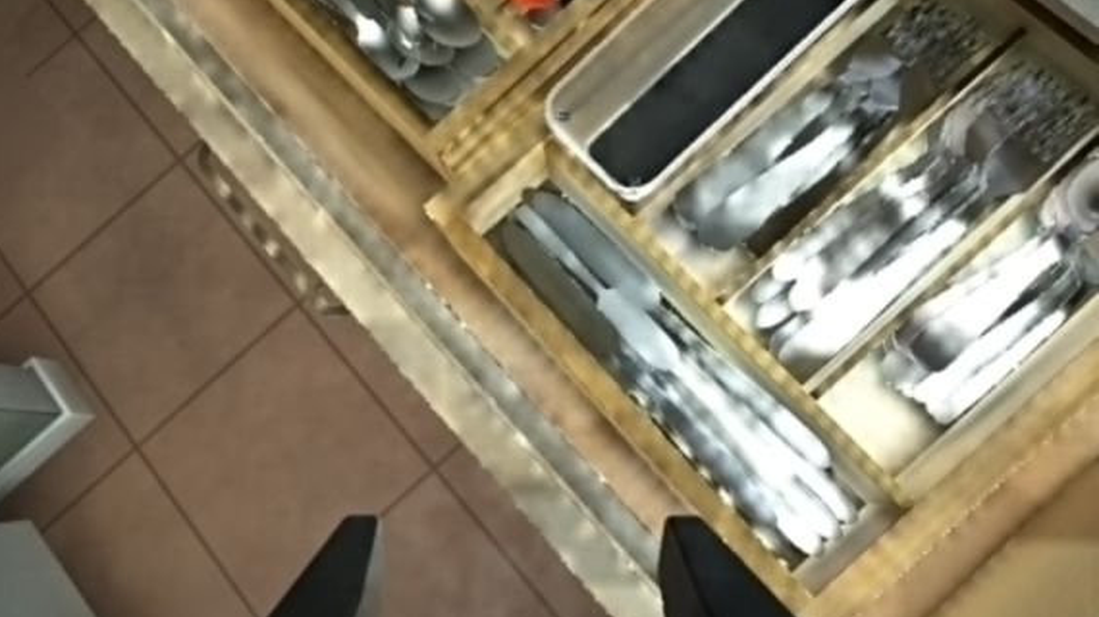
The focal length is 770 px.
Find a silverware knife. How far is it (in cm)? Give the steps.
Pixel: (577, 309)
Edge pixels: (503, 227), (776, 526)
Size in pixels = √((776 − 503)² + (526 − 227)²) = 405 px
True size ≈ 21.9 cm
Depth = focal length × true size / size in pixels = 770 × 21.9 / 405 = 41.6 cm
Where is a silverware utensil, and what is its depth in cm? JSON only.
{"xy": [739, 222], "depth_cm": 44.1}
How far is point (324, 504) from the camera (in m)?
1.18
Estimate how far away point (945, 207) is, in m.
0.42
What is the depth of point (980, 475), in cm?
36.3
